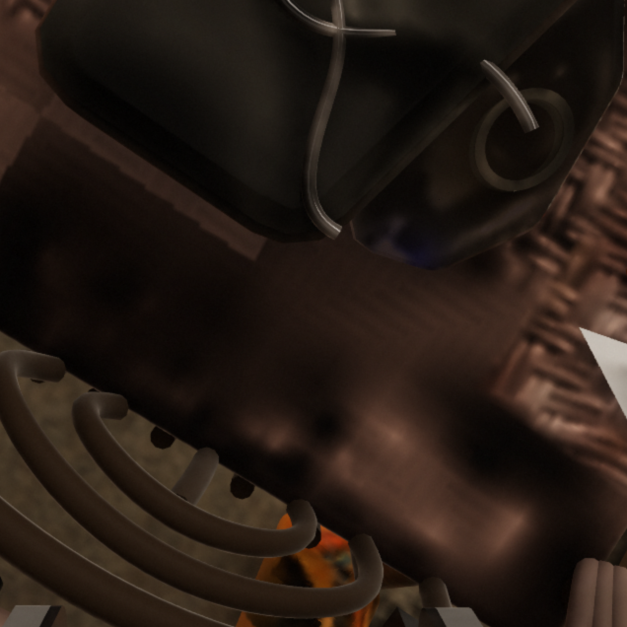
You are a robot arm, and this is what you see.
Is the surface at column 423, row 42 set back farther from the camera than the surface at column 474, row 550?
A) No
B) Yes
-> A
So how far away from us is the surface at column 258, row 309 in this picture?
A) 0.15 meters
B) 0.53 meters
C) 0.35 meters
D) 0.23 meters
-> B
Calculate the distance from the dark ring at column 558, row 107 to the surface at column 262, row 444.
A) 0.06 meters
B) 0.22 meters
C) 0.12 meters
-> B
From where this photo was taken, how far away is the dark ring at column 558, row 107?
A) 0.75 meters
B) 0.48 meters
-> B
